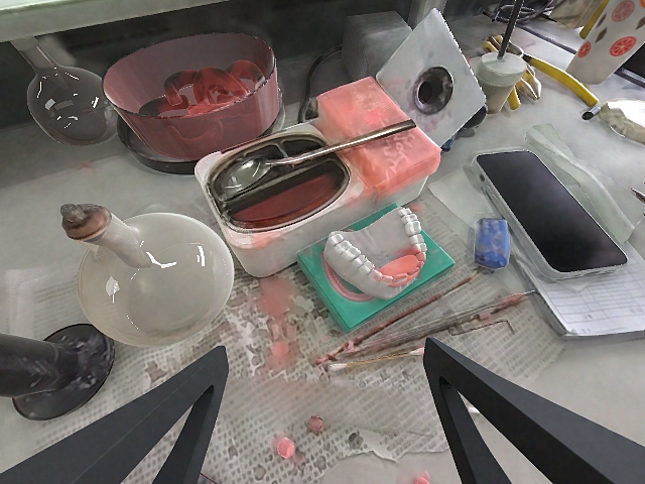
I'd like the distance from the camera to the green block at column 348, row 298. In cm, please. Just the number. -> 19.2
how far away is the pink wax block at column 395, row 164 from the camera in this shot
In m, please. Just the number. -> 0.208
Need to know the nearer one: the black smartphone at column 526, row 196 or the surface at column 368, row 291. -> surface at column 368, row 291
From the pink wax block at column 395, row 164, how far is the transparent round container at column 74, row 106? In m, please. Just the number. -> 0.338
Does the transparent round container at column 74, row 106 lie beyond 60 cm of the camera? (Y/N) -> N
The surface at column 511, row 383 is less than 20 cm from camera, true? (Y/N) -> Y
